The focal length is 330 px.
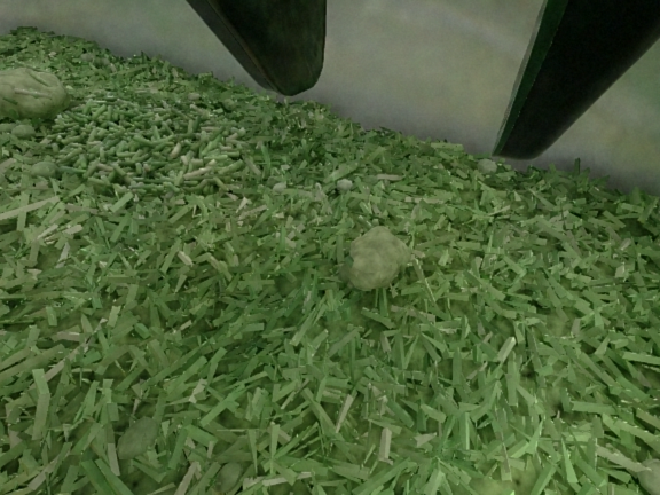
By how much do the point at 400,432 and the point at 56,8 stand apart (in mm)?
251

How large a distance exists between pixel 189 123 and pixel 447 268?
10.5 centimetres

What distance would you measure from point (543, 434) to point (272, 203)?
86 millimetres

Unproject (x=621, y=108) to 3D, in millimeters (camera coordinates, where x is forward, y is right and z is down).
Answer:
(88, 85, -40)

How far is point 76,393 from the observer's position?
0.069 m

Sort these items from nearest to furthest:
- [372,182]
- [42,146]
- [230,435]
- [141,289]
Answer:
[230,435], [141,289], [372,182], [42,146]

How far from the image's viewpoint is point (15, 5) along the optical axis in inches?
7.73

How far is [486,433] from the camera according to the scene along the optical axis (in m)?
0.059

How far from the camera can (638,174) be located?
0.306ft

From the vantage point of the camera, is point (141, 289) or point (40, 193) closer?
point (141, 289)

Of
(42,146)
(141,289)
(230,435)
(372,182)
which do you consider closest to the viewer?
(230,435)

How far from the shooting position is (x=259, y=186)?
4.30 inches

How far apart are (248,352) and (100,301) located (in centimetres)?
3.8

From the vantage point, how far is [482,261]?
8.4cm

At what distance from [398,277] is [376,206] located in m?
0.027

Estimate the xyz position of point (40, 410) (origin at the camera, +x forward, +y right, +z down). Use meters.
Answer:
(0.063, -0.049, 0.028)

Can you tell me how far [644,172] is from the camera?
3.62 inches

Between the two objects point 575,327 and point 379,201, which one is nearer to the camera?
point 575,327

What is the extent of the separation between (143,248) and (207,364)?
4.0 centimetres

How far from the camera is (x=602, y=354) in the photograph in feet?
0.205

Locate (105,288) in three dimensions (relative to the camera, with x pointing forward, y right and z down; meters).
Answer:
(0.088, -0.054, 0.010)

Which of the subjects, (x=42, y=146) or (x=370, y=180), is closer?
(x=370, y=180)

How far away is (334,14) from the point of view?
122 millimetres
